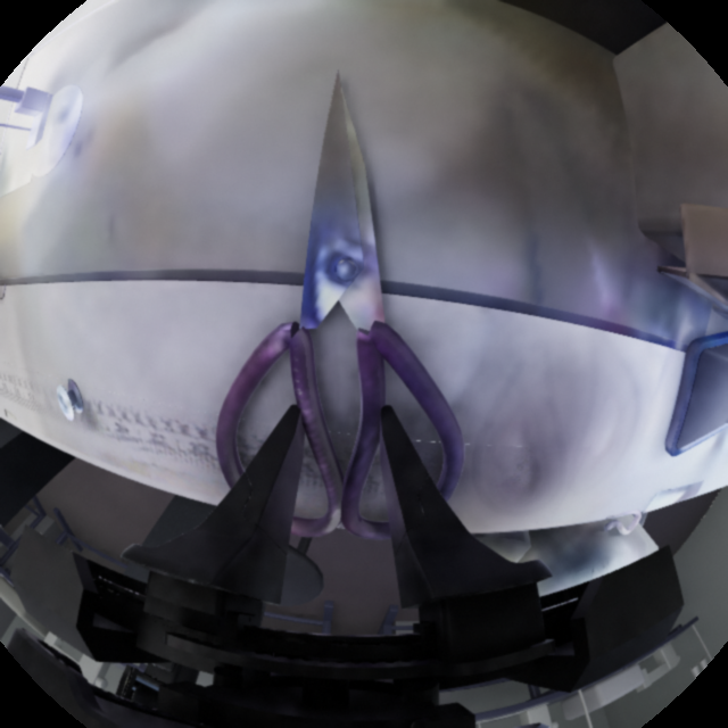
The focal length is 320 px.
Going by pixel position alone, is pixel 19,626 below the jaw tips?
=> yes
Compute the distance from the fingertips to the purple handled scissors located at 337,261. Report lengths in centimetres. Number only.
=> 5.6
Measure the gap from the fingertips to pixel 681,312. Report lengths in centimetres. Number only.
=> 18.1
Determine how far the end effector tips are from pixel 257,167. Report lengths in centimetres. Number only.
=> 9.6
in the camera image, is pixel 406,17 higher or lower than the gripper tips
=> higher
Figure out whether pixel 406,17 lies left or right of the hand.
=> right
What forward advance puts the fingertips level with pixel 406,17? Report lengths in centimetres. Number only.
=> 6.7
